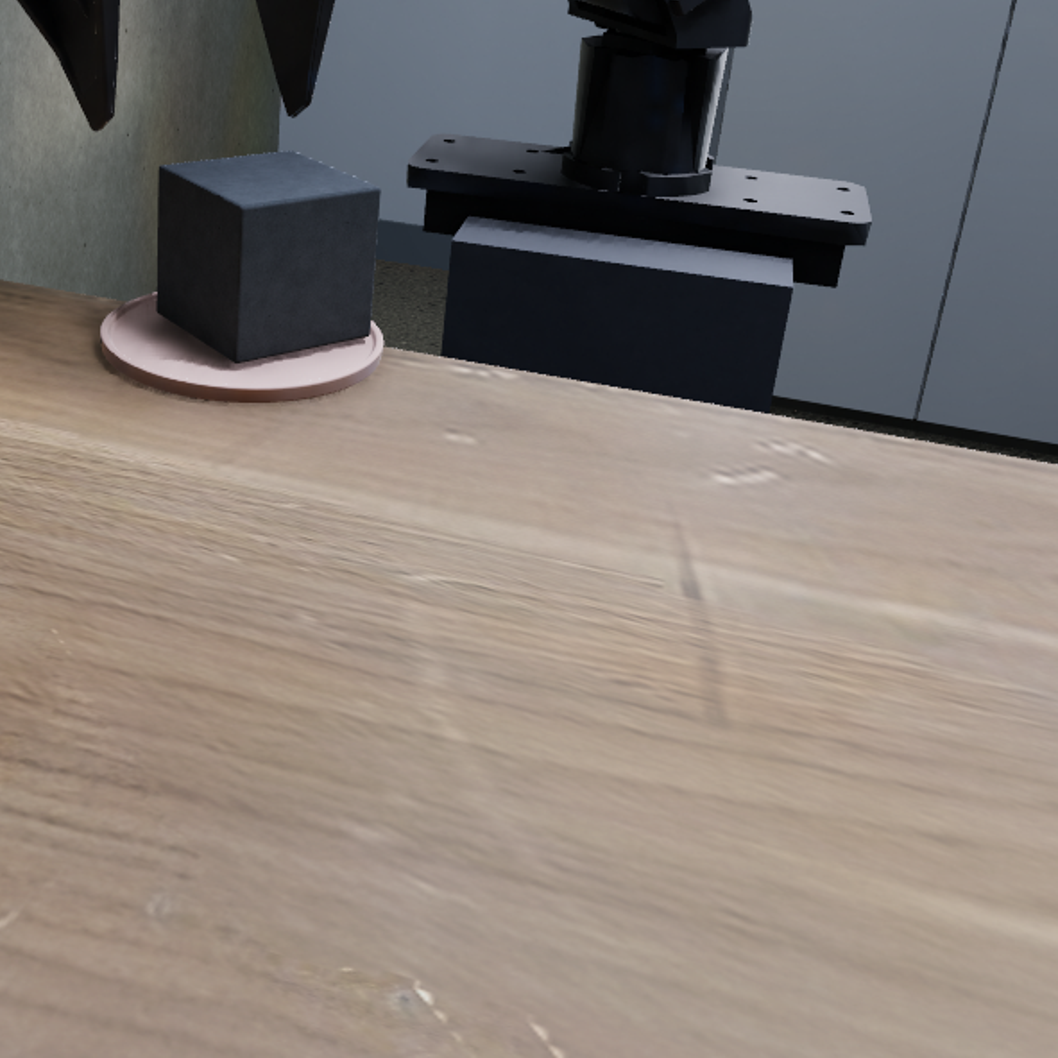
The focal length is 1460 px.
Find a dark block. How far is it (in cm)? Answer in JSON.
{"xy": [249, 222], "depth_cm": 44.4}
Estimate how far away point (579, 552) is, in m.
0.374
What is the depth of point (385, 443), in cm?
42.8
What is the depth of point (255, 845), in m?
0.268
